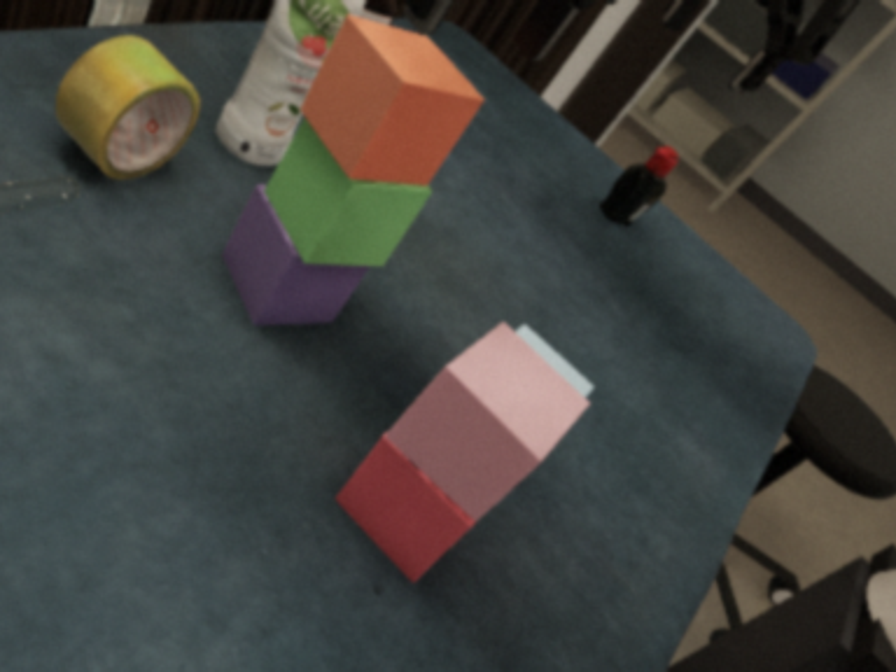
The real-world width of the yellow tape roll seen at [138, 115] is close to 10 centimetres.
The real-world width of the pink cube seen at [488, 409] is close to 9 centimetres.
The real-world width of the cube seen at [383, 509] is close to 7 centimetres.
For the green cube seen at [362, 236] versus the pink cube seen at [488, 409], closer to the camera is the pink cube.
